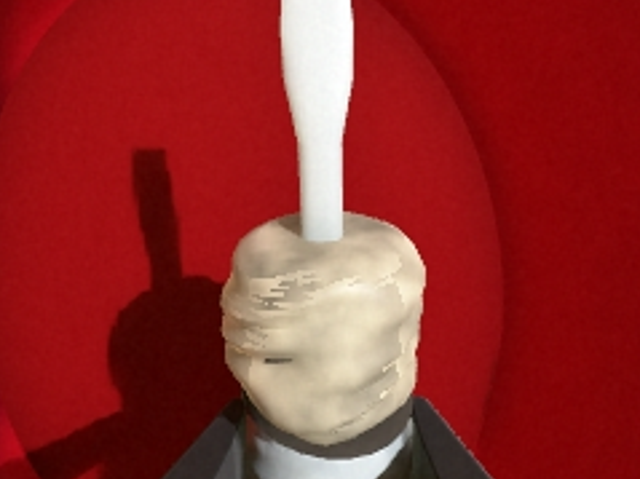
Prompt: how far away is the tape wrapped flat screwdriver @ (290, 338) from the camera in this shot
A rough figure will do.
Response: 8 cm.

Prompt: how far away is pixel (443, 322) from the camera in this shot
A rough figure will do.
Response: 16 cm.

Prompt: how far away is pixel (295, 30) from the camera in this shot
A rough figure will do.
Response: 7 cm.

Prompt: how far away is pixel (467, 410) from the camera in this shot
A rough figure will do.
Response: 17 cm.

